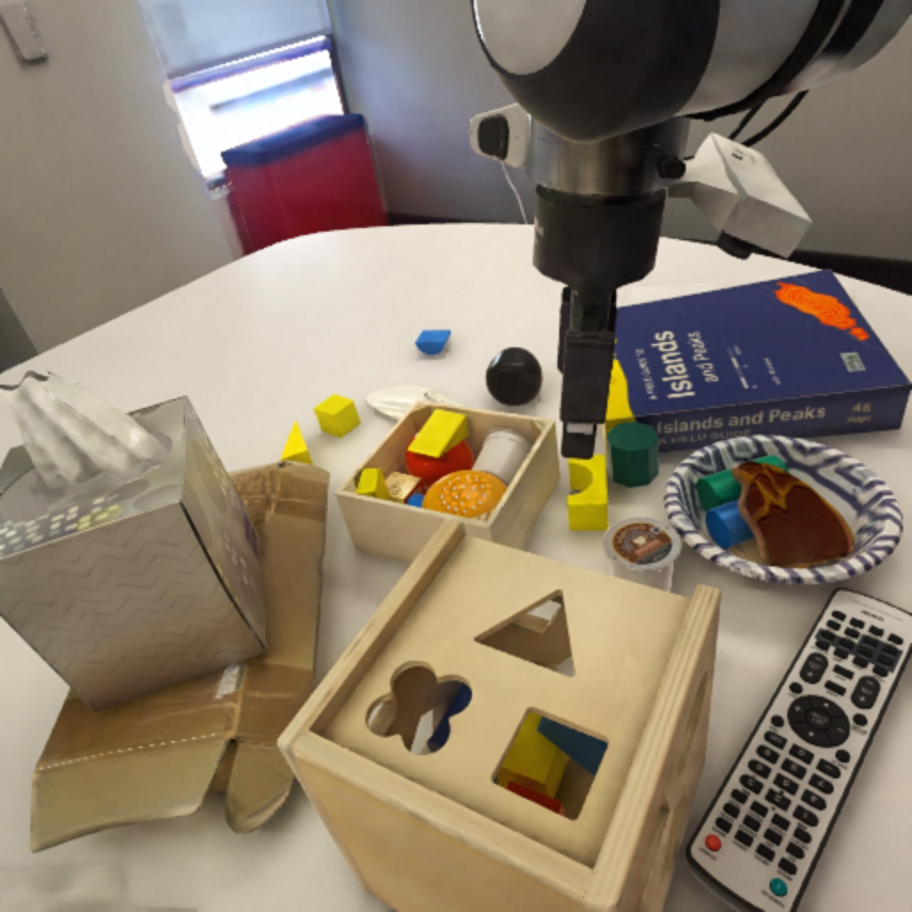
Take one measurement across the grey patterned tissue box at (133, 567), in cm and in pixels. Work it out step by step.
Physical size ≈ 17.3 cm
Opposite edges: (133, 411), (133, 700)
Size in the image = 700 − 411 = 289 px
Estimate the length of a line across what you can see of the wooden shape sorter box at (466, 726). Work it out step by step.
Physical size ≈ 18.0 cm
Opposite edges: (317, 687), (697, 786)
Size in the image = √((697 − 317)² + (786 − 687)²) = 393 px
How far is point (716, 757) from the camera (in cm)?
38.2
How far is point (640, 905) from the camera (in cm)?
25.6
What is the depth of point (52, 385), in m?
0.382
